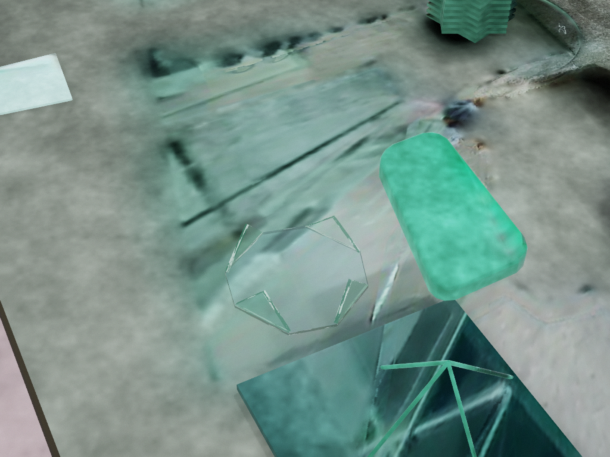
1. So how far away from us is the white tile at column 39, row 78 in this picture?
about 53.2 inches
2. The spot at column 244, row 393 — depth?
about 39.4 inches
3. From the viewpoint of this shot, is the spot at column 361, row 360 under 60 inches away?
yes
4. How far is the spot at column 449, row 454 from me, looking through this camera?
about 37.7 inches
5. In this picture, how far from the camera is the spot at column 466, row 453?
about 37.7 inches
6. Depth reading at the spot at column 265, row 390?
about 39.5 inches
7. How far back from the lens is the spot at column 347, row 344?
about 41.1 inches
